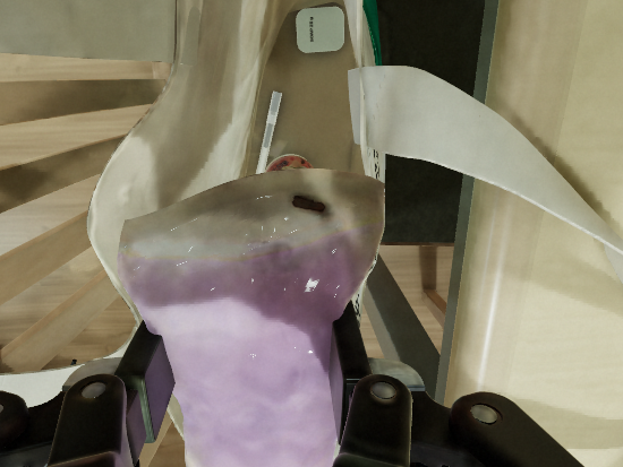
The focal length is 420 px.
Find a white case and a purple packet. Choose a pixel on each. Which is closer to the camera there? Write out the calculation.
White case: at (315, 36), depth ≈ 46.2 cm
Purple packet: at (240, 299), depth ≈ 10.7 cm
Comparison: 10.7 < 46.2
Closer: purple packet
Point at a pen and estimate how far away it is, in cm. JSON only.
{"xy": [271, 113], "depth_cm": 50.2}
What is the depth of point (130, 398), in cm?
9.2
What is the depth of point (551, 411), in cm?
28.8
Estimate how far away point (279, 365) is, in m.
0.12
